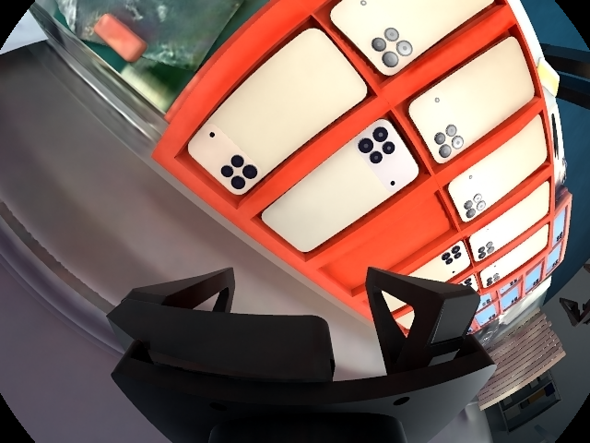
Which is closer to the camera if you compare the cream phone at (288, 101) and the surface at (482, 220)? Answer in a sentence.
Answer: Of the cream phone at (288, 101) and the surface at (482, 220), the lower depth value goes to the cream phone at (288, 101).
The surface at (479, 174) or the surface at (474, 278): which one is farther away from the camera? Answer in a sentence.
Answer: Of the surface at (479, 174) and the surface at (474, 278), the camera is farther from the surface at (474, 278).
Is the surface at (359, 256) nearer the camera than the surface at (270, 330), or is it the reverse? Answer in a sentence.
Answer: Between the surface at (359, 256) and the surface at (270, 330), the one more in the foreground is the surface at (270, 330).
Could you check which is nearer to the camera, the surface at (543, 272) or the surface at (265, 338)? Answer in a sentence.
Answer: When the surface at (543, 272) and the surface at (265, 338) are compared by distance to the camera, the closer is the surface at (265, 338).
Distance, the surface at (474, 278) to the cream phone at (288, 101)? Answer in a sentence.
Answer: The distance of the surface at (474, 278) from the cream phone at (288, 101) is about 40.1 cm.
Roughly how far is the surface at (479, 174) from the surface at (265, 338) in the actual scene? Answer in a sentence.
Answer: The Euclidean distance from the surface at (479, 174) to the surface at (265, 338) measures 28.0 cm.
